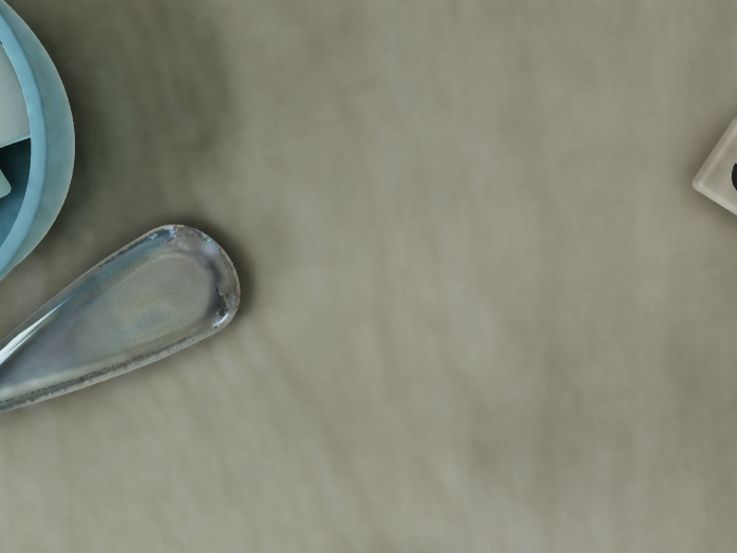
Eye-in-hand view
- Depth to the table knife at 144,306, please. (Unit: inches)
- It's roughly 5.7 in from the lens.
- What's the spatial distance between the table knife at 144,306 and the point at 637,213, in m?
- 0.113 m or so.
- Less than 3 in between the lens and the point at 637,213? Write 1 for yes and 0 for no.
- 0
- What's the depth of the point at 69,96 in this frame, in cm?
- The camera is 14.3 cm from the point at 69,96.
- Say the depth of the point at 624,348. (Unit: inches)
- Its depth is about 5.8 in.
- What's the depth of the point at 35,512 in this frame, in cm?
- It's 16.6 cm away.
